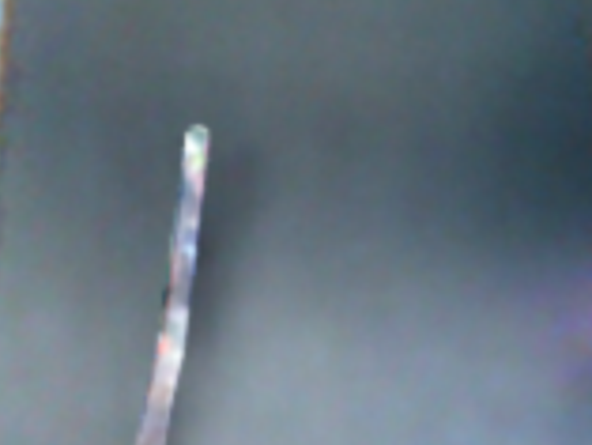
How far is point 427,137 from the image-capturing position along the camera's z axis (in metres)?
0.104

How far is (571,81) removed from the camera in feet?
0.351

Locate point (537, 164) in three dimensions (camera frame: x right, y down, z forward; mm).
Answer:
(24, -6, 105)

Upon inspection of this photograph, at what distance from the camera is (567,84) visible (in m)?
0.107

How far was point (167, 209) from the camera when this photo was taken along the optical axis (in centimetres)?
9.9

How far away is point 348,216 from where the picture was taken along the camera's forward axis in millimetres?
101

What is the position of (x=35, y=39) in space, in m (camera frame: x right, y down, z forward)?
(-0.027, -0.019, 0.101)

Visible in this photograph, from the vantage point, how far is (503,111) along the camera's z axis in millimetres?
105

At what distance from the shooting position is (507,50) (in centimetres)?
10.7

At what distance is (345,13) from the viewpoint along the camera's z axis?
0.347ft

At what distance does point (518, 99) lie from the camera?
0.106 metres
